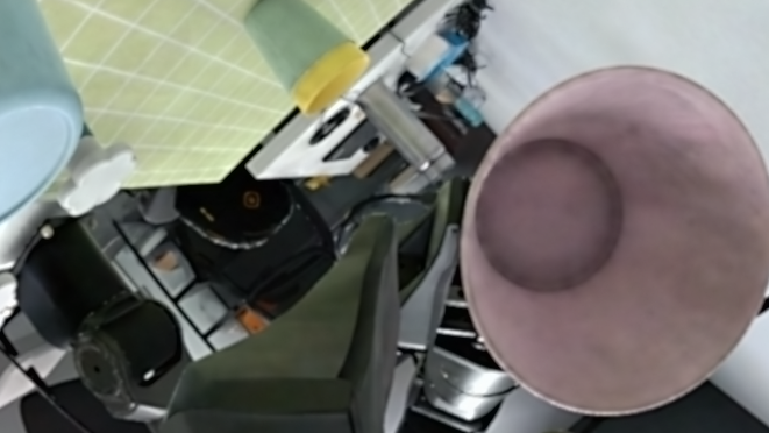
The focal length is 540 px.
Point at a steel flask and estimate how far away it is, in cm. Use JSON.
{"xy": [385, 103], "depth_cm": 113.3}
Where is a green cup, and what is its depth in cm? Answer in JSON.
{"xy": [286, 44], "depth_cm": 43.0}
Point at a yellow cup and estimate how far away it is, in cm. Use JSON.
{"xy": [311, 92], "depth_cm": 43.2}
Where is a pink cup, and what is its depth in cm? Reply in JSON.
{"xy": [656, 290], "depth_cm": 14.7}
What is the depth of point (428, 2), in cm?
104.1
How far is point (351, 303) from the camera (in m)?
0.076
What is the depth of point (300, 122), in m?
1.044
